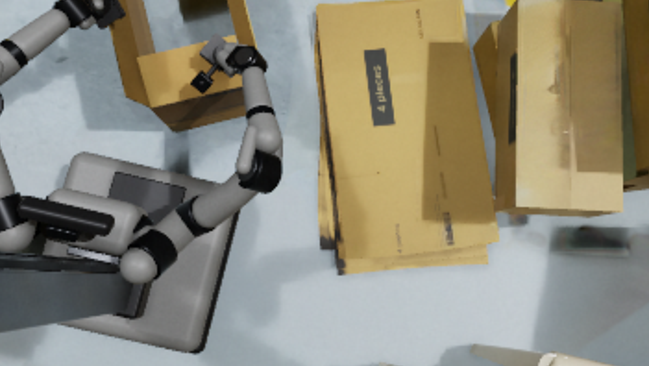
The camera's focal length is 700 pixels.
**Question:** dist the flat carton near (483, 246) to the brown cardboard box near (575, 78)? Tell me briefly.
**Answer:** The distance is about 2.0 feet.

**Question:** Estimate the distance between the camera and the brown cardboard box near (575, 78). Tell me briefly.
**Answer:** Its depth is about 5.7 feet.

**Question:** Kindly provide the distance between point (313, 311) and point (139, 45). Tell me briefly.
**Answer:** About 3.0 feet apart.

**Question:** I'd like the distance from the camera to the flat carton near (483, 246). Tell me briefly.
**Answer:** It's roughly 7.0 feet from the lens.

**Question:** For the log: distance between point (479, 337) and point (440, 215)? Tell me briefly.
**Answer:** Estimated: 1.3 feet.

